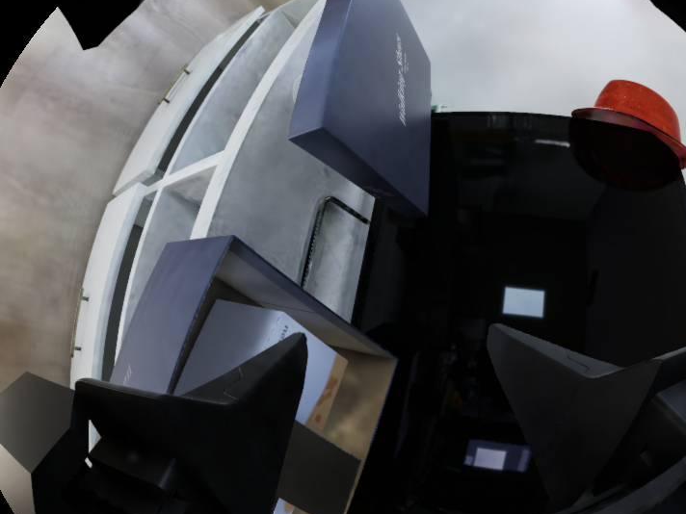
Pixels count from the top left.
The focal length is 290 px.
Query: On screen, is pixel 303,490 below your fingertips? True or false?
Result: True.
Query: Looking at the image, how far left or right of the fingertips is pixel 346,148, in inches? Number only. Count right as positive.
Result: -1.1
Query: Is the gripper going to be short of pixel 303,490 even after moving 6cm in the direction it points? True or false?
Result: False.
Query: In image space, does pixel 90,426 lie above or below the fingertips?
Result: Below.
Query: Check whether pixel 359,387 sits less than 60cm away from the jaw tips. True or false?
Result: True.
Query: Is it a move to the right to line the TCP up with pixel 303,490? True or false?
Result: False.
